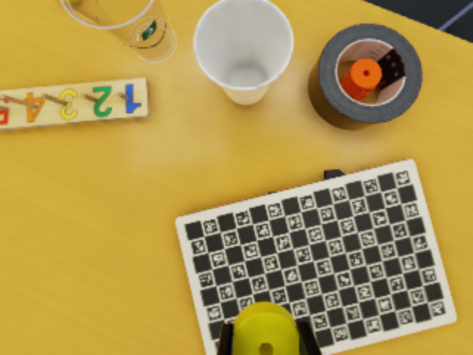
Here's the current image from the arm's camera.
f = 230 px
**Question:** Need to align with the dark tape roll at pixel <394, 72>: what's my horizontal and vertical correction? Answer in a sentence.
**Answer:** 0.17 meters to the right and 0.20 meters up should do it.

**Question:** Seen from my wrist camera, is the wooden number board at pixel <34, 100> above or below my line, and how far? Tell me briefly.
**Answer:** Roughly 0.18 meters up.

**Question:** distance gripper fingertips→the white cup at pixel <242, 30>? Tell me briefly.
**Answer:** Estimated at 0.26 meters.

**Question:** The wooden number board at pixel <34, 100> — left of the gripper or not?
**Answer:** yes

